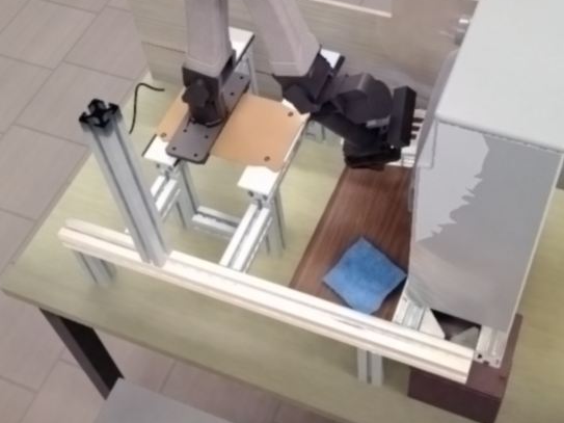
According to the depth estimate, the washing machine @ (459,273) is 109 centimetres from the camera.
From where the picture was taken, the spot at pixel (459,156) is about 88 centimetres away.
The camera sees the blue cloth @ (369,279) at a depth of 128 centimetres.
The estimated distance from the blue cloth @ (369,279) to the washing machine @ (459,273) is 21 centimetres.
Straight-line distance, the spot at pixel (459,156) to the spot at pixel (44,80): 221 centimetres.
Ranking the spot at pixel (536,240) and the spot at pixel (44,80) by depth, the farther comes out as the spot at pixel (44,80).
